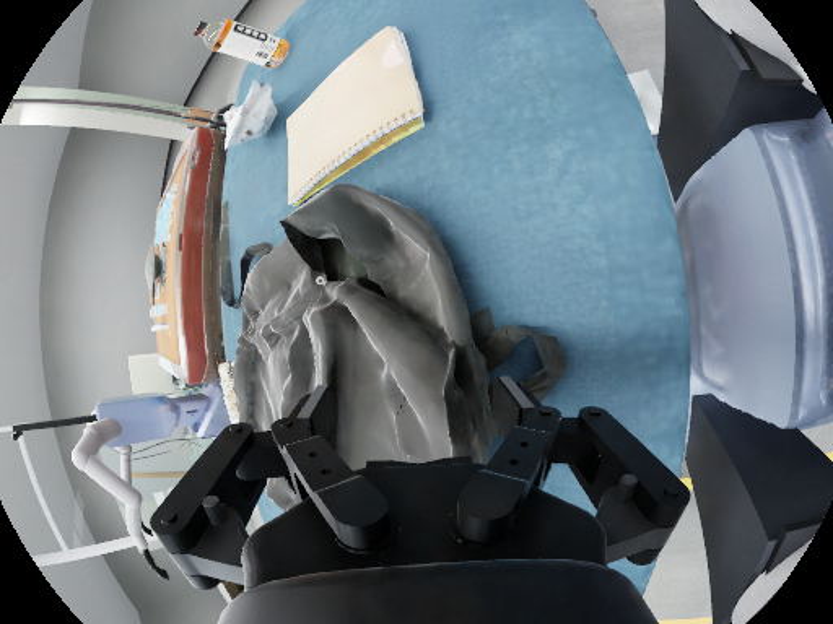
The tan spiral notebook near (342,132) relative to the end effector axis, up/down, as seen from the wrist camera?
8.2 inches up

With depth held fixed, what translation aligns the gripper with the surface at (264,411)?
8.4 inches left, then 5.8 inches down

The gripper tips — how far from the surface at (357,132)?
10.5 inches

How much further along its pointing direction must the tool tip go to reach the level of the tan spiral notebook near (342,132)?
7.3 inches

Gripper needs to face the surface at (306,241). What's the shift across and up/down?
4.1 inches left, then 3.4 inches up

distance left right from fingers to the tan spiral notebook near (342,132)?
2.9 inches left

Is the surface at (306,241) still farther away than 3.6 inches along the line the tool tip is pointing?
yes

